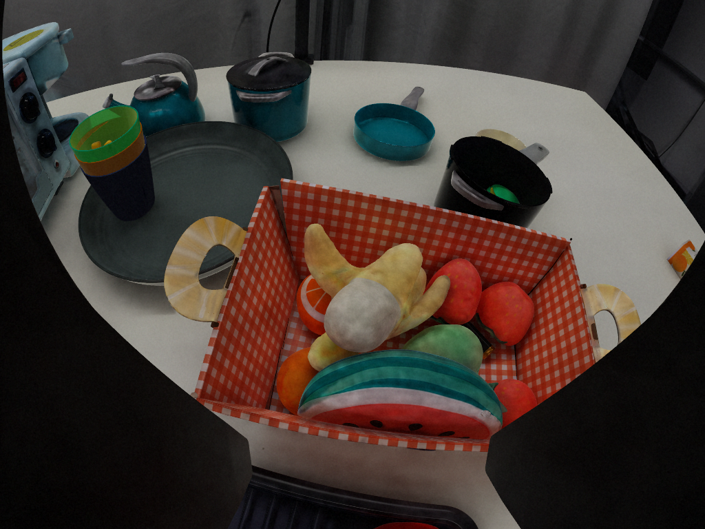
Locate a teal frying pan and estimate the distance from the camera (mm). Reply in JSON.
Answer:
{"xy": [405, 125], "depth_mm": 517}

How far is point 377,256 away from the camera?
1.017ft

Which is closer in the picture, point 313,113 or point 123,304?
point 123,304

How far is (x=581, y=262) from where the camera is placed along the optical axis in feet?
1.297

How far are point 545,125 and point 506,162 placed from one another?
0.310 meters

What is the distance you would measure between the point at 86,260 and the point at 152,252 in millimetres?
90

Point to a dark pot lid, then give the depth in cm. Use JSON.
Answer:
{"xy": [260, 70], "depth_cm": 40.6}

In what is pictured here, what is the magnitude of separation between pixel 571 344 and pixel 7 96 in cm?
58.3

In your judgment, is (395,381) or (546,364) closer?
(395,381)

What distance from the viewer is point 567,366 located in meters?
0.238

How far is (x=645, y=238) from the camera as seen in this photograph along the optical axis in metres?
0.443

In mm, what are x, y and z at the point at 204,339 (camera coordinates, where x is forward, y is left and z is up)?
(299, 131, -66)

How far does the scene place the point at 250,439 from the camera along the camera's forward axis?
25.5 cm

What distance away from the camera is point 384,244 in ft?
0.989

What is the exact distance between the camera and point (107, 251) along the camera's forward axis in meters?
0.329

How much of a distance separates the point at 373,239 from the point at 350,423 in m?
0.151

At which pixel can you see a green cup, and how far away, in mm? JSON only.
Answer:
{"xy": [94, 127], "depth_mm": 299}

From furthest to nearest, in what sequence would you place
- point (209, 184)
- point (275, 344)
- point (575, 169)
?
point (575, 169) > point (209, 184) > point (275, 344)

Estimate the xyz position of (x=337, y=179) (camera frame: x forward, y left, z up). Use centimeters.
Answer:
(43.2, 1.9, 10.3)

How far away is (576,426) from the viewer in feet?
0.158
